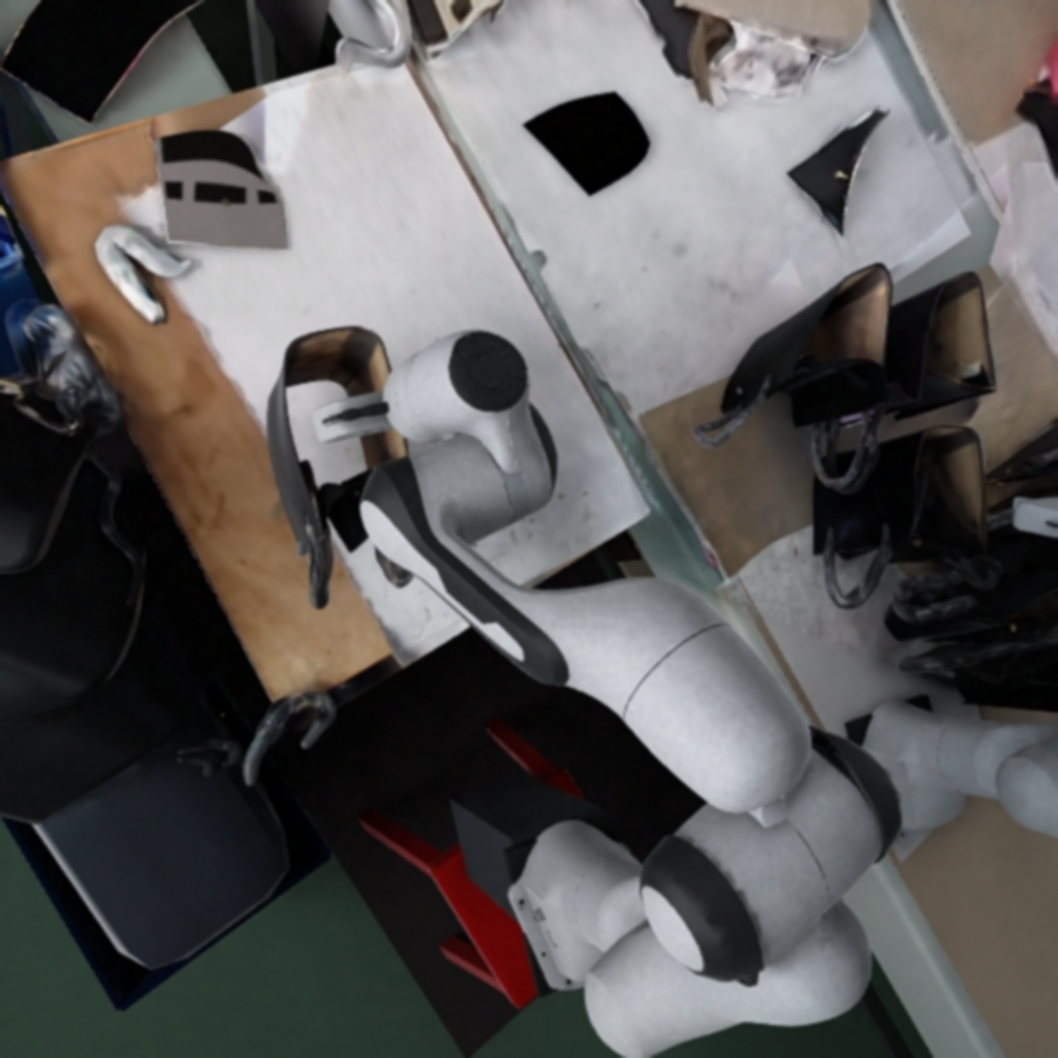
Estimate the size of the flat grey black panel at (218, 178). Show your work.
True size: about 16.4 cm
Edges: (212, 129), (228, 246)
Apparent size = sqrt((228 - 212)^2 + (246 - 129)^2) = 118 px
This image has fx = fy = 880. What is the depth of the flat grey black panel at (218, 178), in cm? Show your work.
Distance = focal length * true size / apparent size = 880 * 16.4 / 118 = 122.3 cm
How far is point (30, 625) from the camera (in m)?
0.964
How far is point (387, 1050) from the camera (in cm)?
185.7
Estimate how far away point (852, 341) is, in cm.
133.7
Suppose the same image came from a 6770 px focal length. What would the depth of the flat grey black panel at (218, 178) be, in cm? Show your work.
Distance = focal length * true size / apparent size = 6770 * 16.4 / 118 = 940.9 cm
